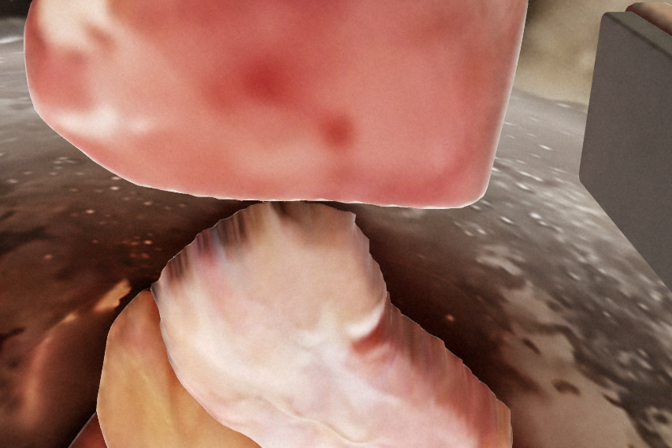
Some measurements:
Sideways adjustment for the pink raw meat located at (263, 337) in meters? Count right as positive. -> 0.004
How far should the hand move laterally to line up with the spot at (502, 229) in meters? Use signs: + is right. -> 0.075
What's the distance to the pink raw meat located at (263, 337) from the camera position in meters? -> 0.300
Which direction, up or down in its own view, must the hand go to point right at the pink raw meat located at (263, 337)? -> down
